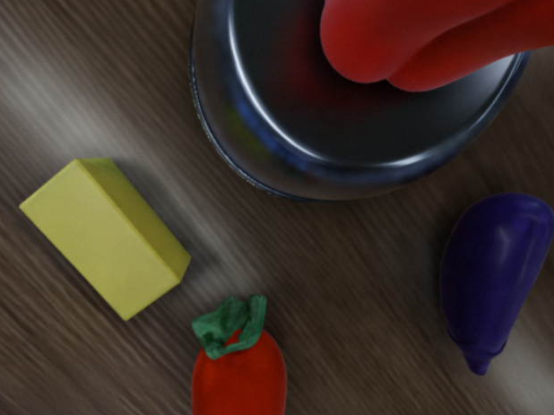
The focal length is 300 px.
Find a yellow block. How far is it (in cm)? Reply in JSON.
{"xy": [91, 204], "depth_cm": 10.9}
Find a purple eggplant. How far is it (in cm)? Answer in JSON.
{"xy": [473, 313], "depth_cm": 12.6}
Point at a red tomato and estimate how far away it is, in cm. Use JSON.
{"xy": [240, 407], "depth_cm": 11.0}
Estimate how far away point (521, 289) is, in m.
0.116
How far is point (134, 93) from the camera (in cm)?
12.9
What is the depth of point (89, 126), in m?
0.132
